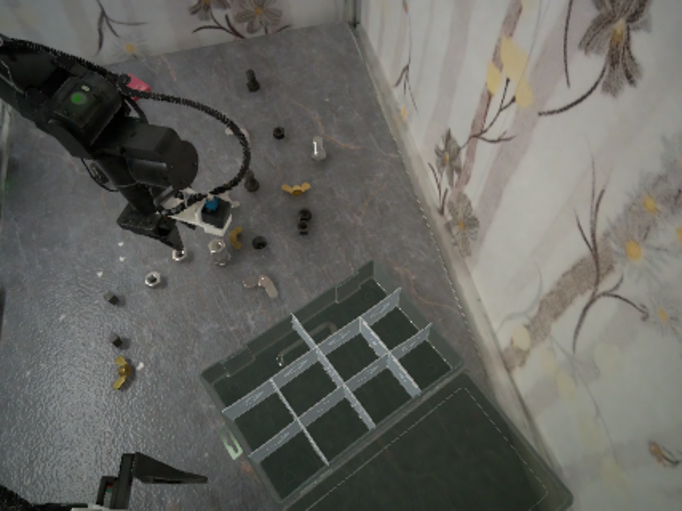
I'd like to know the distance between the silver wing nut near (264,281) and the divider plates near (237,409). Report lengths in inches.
7.8 inches
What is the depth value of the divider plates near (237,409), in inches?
26.4 inches
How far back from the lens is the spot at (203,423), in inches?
27.4 inches
